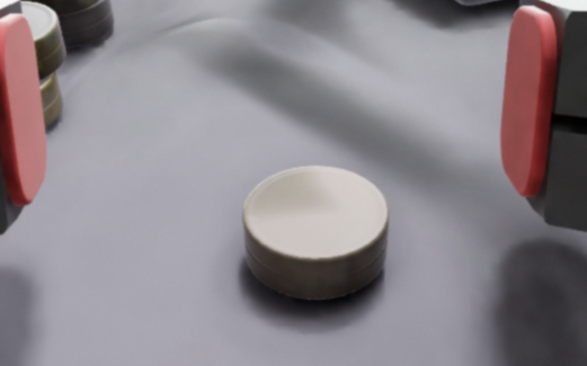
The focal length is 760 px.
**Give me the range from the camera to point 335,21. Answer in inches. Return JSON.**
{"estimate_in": 10.9}

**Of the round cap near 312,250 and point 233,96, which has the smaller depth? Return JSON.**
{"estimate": "round cap near 312,250"}

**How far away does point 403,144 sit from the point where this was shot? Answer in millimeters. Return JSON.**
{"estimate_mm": 214}

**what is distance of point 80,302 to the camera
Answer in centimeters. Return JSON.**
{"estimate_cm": 17.0}

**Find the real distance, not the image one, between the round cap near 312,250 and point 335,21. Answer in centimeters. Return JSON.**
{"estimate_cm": 13.7}

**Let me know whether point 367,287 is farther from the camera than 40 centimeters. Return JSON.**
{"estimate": false}

